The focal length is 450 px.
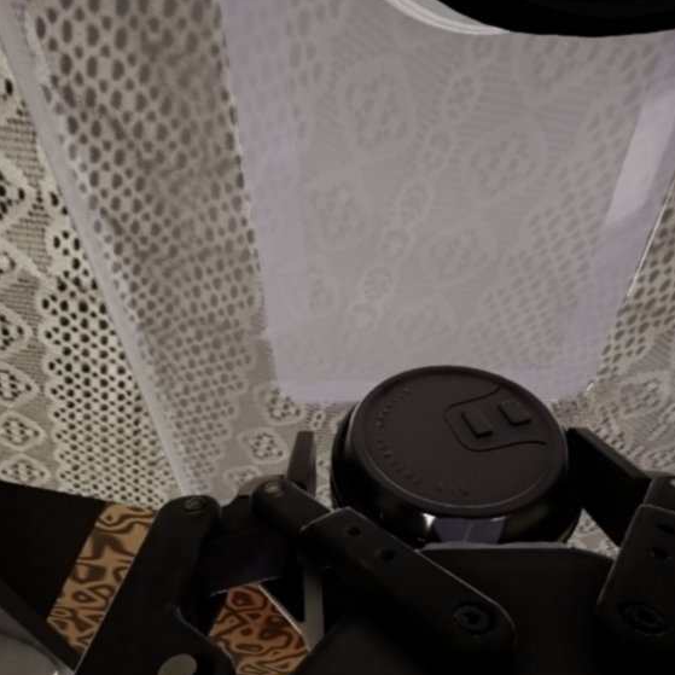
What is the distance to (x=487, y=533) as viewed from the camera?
11.6 cm

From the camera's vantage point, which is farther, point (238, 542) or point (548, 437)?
point (548, 437)

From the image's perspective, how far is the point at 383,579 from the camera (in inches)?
2.85

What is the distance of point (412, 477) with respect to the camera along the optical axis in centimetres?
12.8

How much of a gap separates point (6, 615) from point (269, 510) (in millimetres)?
309

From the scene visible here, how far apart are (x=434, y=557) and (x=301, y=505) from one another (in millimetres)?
32

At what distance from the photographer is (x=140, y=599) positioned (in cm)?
7.5

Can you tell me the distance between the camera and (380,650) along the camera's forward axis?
6.6cm

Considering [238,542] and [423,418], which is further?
[423,418]

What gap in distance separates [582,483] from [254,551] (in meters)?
0.098

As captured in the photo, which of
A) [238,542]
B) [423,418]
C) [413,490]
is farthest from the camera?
[423,418]

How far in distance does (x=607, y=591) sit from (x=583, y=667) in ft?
0.041

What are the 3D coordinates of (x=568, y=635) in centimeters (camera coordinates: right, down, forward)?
(3.7, 4.7, 6.7)

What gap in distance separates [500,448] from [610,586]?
6.5cm

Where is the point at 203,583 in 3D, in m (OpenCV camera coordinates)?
(-0.031, 0.058, 0.102)

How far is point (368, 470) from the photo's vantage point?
0.427 feet

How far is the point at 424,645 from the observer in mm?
65

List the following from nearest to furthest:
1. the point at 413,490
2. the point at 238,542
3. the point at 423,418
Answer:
the point at 238,542 < the point at 413,490 < the point at 423,418

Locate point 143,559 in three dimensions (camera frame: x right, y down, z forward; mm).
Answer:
(-38, 44, 85)

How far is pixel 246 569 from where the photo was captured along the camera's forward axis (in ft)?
0.343

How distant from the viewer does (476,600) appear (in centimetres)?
6.7
